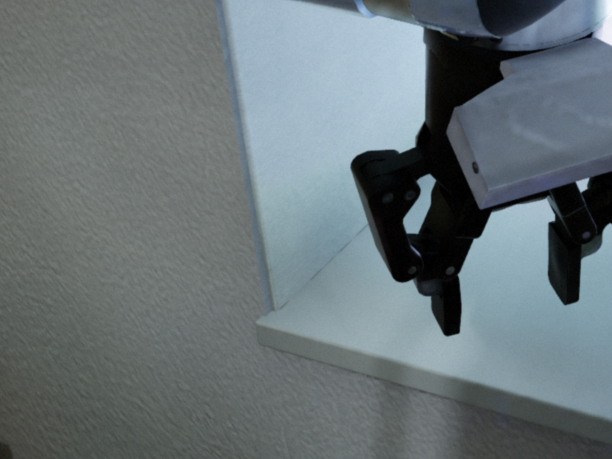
Compared with the point at column 122, row 2, is the point at column 518, row 12 closer to the camera? Return JSON.
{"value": true}

Estimate depth: the point at column 282, row 57. Report lengths in metres. Return JSON.
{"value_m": 1.073}

Which one is farther, camera-wise: the point at column 176, row 317 or the point at column 456, row 256? Return JSON.
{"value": "point at column 176, row 317"}

How far is the point at column 216, row 348 from me, looking through this camera? Report lengths in metres. Return JSON.
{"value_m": 1.162}

